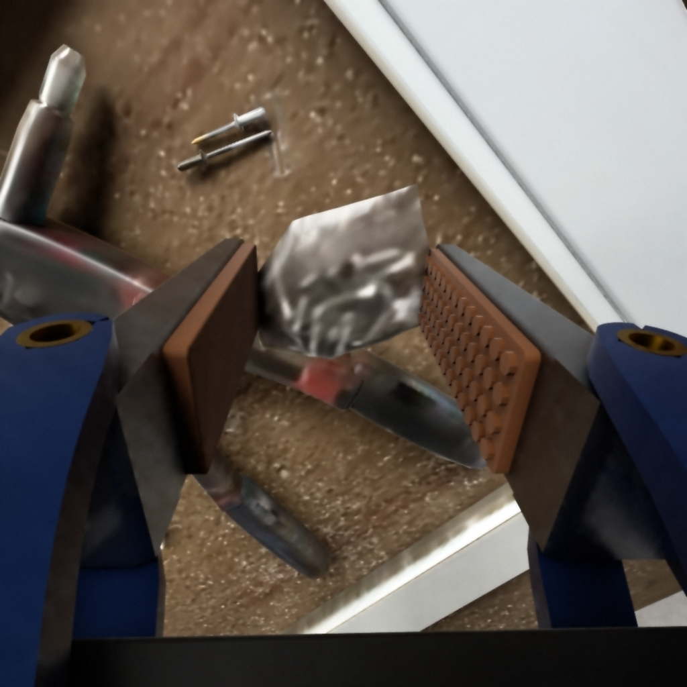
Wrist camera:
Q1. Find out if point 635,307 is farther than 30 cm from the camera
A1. no

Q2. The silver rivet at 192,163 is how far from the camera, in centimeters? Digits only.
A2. 15.7

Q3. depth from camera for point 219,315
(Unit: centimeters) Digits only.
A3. 6.2

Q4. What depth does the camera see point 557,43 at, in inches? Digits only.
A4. 5.1

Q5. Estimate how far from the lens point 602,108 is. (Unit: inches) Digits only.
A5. 5.4

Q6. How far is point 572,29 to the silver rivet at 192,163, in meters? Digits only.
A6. 0.136

